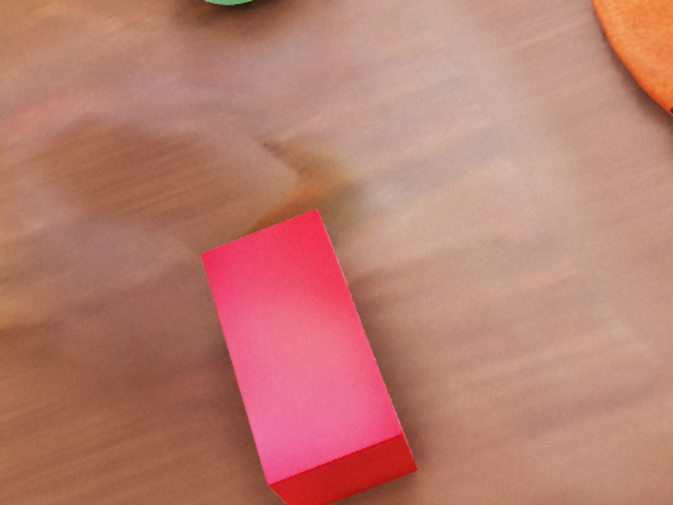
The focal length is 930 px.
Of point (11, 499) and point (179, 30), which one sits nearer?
point (11, 499)

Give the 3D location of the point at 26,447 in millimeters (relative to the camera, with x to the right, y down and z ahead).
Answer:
(-78, 49, 234)

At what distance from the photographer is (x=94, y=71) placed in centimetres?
28.9

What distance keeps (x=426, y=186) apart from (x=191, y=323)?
7.1 centimetres

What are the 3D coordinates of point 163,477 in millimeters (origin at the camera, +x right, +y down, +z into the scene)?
(-41, 54, 224)

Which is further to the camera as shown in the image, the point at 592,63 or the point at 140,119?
the point at 140,119

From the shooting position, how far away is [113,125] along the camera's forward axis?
0.278m

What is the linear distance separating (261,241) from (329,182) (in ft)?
0.146

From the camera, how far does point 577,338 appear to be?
0.221 metres

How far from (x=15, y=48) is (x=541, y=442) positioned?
206 millimetres

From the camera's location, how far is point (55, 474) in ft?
0.752

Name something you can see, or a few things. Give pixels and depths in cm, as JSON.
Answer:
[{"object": "red arch block", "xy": [293, 379], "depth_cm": 19.8}]

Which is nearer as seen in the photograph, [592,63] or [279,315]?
[279,315]

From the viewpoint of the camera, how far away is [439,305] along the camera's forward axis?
23.1 cm

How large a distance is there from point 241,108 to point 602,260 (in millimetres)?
111

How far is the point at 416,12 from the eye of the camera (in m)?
0.276

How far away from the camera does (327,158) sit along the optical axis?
25.8 centimetres

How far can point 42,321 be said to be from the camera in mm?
250
